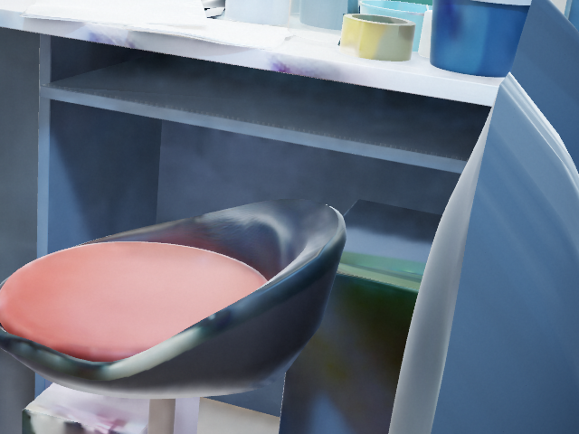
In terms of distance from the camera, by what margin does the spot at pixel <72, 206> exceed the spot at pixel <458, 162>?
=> Approx. 33 centimeters
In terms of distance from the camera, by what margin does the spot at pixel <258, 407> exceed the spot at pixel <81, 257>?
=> Approx. 79 centimeters
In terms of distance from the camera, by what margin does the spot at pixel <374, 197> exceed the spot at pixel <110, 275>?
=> Approx. 63 centimeters
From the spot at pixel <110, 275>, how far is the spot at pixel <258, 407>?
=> Approx. 91 centimeters
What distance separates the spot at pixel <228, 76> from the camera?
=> Approx. 156 centimeters
